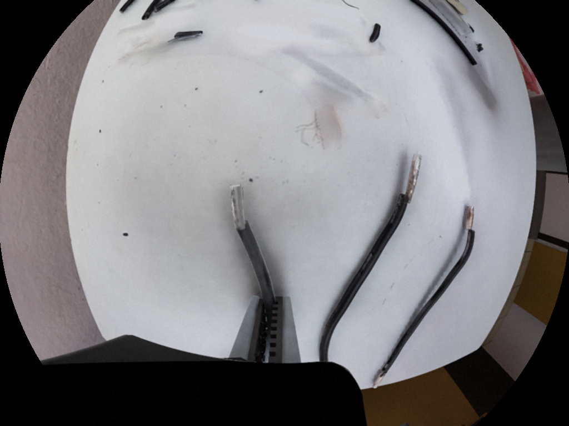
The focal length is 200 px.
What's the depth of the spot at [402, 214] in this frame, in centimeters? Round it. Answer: About 8 cm.
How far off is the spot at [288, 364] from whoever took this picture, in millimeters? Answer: About 13 mm.
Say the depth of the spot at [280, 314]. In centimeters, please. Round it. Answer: About 7 cm.
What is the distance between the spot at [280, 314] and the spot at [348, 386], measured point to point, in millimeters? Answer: About 61 mm.
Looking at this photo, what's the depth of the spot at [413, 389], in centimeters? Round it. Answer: About 18 cm.
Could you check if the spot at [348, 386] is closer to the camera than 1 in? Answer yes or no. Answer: Yes.
